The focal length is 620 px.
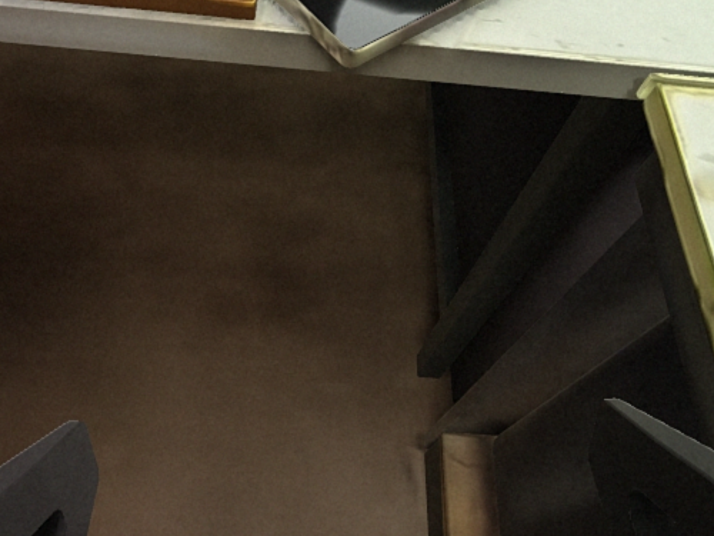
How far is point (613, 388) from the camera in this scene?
22.06 inches

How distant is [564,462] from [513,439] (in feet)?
0.450

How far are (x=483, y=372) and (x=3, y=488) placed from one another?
83.4 cm

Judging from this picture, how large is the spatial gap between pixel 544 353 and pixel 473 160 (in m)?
0.449

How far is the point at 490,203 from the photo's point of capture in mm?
895

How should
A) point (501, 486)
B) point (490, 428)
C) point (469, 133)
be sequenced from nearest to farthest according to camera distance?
1. point (501, 486)
2. point (490, 428)
3. point (469, 133)

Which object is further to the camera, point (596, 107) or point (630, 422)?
point (596, 107)

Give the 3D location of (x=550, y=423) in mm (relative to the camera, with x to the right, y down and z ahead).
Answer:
(204, 164, 677)

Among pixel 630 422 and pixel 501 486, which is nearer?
pixel 630 422

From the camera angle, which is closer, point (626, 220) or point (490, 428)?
point (626, 220)

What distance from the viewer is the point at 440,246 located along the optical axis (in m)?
0.983

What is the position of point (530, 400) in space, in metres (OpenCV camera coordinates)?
(0.204, 0.157, 0.755)

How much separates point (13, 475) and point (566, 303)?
0.508 meters

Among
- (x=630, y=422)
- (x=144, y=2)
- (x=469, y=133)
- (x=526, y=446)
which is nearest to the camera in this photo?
(x=630, y=422)

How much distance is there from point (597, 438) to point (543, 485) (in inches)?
24.68

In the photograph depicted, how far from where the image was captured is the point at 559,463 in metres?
0.651

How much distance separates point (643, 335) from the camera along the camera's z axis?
1.747 feet

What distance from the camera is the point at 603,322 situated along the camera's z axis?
0.551 meters

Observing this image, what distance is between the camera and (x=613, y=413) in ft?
0.342

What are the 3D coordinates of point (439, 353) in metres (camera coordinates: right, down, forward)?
(0.122, 0.128, 0.950)

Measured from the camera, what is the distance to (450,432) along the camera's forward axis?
35.19 inches

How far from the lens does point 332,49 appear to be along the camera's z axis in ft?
1.044

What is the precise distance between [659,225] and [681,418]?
6.87 inches
